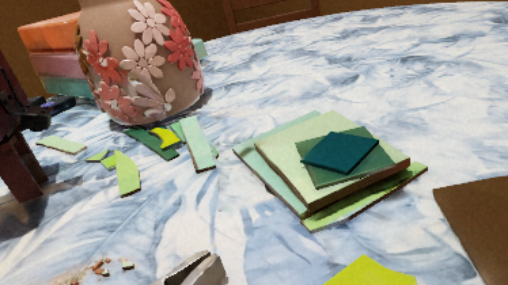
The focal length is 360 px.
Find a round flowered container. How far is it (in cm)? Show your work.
Pixel: (116, 27)
Edge pixels: (81, 70), (190, 34)
Span in the image = sqrt((190 - 81)**2 + (70 - 34)**2) = 115 px
Physical span ~ 16.0 cm
Distance = focal length * physical span / span in the image = 360 * 16.0 / 115 = 50.1 cm
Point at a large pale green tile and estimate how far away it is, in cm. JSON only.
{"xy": [285, 164], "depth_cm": 32.5}
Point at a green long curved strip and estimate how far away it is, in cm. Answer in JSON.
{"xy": [125, 178], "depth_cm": 39.4}
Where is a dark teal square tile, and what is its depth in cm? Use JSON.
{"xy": [336, 144], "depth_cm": 32.5}
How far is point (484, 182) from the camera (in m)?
0.28
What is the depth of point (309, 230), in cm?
27.2
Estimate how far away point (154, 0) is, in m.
0.51
